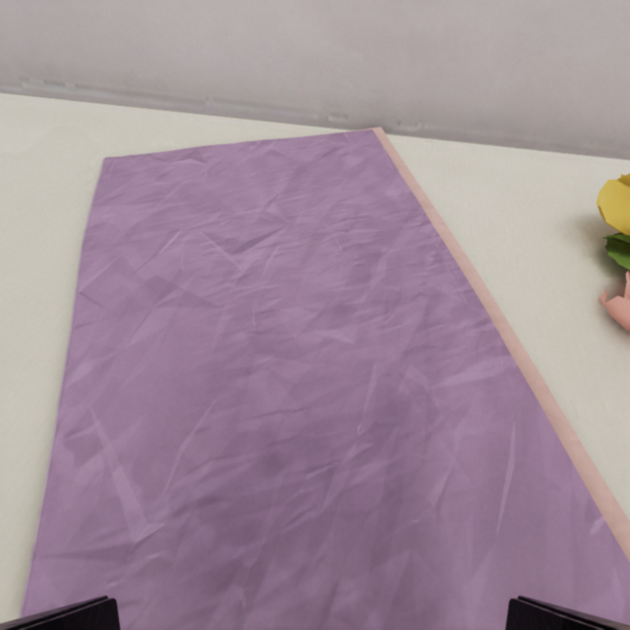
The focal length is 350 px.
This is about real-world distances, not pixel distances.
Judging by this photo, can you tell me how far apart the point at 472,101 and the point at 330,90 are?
0.450 feet

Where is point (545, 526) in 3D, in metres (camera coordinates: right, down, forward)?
(0.095, 0.087, 0.146)

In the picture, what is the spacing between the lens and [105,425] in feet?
0.555

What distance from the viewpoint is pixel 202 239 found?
0.247 meters

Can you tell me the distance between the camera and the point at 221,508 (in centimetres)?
14.9

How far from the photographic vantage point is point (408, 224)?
26.0 cm

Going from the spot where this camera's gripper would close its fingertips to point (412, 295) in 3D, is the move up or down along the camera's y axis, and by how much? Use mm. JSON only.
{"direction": "up", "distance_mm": 71}

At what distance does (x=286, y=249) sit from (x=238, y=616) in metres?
0.191

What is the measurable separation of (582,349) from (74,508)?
26.5 centimetres

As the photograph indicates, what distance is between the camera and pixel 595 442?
171 mm

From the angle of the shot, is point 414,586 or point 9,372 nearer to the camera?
point 414,586

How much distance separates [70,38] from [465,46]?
38.9 cm

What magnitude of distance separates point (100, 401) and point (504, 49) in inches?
15.78

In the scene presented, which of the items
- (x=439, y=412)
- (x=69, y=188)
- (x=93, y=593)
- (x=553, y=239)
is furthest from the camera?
(x=69, y=188)

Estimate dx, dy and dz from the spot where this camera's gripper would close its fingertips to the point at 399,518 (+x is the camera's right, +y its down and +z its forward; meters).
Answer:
(0.037, 0.025, 0.069)

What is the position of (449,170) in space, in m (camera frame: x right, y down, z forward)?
(0.117, -0.126, 0.310)

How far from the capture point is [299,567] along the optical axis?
0.451 feet

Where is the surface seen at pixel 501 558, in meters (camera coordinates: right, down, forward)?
(0.074, 0.096, 0.140)

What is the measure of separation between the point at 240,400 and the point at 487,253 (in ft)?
0.635

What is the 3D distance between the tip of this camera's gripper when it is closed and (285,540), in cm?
7.2

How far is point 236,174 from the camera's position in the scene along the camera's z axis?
0.295 metres

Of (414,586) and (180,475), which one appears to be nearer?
(414,586)

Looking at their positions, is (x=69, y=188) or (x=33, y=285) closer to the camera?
(x=33, y=285)

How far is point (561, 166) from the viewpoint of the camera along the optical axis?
0.316m

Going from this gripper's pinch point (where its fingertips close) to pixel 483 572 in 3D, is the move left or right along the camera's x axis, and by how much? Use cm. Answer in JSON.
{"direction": "right", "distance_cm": 6.6}

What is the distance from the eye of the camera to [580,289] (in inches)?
9.02

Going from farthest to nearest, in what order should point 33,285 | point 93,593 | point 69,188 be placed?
point 69,188
point 33,285
point 93,593
